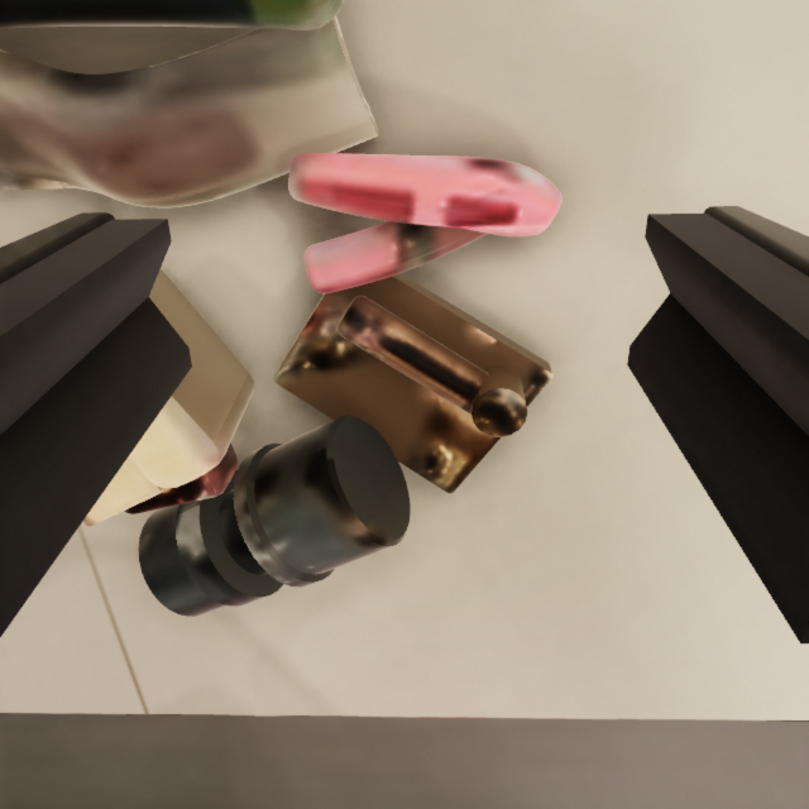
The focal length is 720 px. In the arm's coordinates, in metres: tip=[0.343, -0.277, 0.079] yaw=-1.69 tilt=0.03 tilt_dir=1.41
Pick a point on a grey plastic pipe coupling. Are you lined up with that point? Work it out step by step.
Grey plastic pipe coupling: at (201, 546)
Where the gripper would land: (418, 220)
Gap right in the picture: about -0.048 m
Gap up in the picture: about -0.069 m
Picture right, in the arm's axes = (cos(yaw), sin(yaw)) = (cos(-1.69), sin(-1.69)) = (-0.119, -0.993)
Picture up, in the arm's axes = (-sin(yaw), cos(yaw)) = (0.993, -0.119)
Move = gap right * picture right + gap up * picture up = -0.048 * (-0.119, -0.993) + (-0.069) * (0.993, -0.119) = (-0.063, 0.056) m
Target = tip + move = (0.343, -0.277) + (-0.063, 0.056) = (0.280, -0.221) m
Distance to move = sqrt((-0.063)^2 + 0.056^2) = 0.084 m
Lined up (within 0.02 m)? 0.084 >= 0.02, so no
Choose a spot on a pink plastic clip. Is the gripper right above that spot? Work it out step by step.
Pink plastic clip: at (484, 192)
Where the gripper would land: (418, 220)
Gap right in the picture: about 0.014 m
Gap up in the picture: about 0.005 m
Picture right, in the arm's axes = (cos(yaw), sin(yaw)) = (cos(-1.69), sin(-1.69)) = (-0.119, -0.993)
Picture up, in the arm's axes = (-sin(yaw), cos(yaw)) = (0.993, -0.119)
Move = gap right * picture right + gap up * picture up = 0.014 * (-0.119, -0.993) + 0.005 * (0.993, -0.119) = (0.003, -0.014) m
Target = tip + move = (0.343, -0.277) + (0.003, -0.014) = (0.346, -0.291) m
Distance to move = sqrt(0.003^2 + (-0.014)^2) = 0.014 m
Lined up (within 0.02 m)? 0.014 < 0.02, so yes
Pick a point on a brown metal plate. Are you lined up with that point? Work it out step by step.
Brown metal plate: at (369, 359)
Where the gripper would land: (418, 220)
Gap right in the picture: about -0.011 m
Gap up in the picture: about -0.034 m
Picture right, in the arm's axes = (cos(yaw), sin(yaw)) = (cos(-1.69), sin(-1.69)) = (-0.119, -0.993)
Picture up, in the arm's axes = (-sin(yaw), cos(yaw)) = (0.993, -0.119)
Move = gap right * picture right + gap up * picture up = -0.011 * (-0.119, -0.993) + (-0.034) * (0.993, -0.119) = (-0.032, 0.015) m
Target = tip + move = (0.343, -0.277) + (-0.032, 0.015) = (0.311, -0.262) m
Distance to move = sqrt((-0.032)^2 + 0.015^2) = 0.035 m
Lined up (within 0.02 m)? 0.035 >= 0.02, so no
